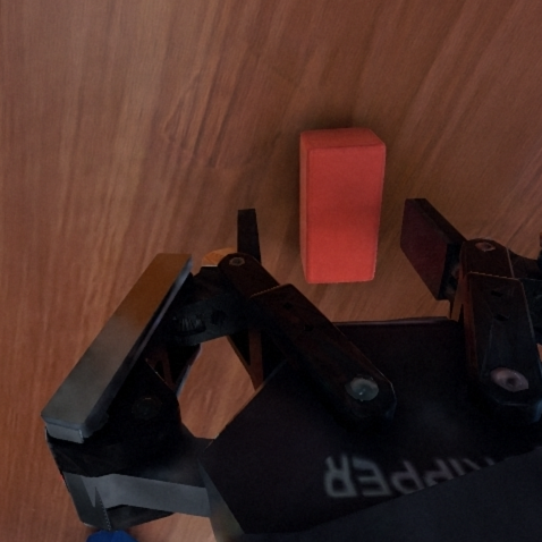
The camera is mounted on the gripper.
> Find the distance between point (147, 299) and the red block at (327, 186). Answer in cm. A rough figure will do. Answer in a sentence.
I get 9cm.
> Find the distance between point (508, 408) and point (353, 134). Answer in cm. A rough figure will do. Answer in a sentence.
I get 12cm.
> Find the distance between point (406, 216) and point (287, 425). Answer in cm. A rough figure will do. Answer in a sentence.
I get 11cm.
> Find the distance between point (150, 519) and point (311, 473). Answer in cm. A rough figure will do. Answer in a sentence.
I get 4cm.
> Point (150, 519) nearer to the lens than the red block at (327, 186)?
Yes
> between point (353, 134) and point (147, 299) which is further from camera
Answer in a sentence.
It would be point (353, 134).
